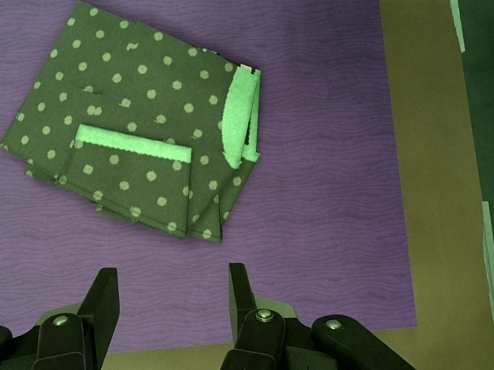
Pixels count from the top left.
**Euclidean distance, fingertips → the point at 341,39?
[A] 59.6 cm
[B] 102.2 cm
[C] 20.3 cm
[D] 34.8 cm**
[D] 34.8 cm

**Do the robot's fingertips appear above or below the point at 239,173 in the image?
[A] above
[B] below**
[B] below

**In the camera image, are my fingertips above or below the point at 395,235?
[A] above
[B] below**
[B] below

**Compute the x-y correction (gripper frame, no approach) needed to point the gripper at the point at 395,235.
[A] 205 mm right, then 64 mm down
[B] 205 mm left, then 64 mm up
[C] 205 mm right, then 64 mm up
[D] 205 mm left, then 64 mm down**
[A] 205 mm right, then 64 mm down

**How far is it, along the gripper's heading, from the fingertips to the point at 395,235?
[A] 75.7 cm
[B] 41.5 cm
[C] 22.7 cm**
[C] 22.7 cm

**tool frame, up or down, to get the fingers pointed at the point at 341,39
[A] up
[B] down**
[A] up

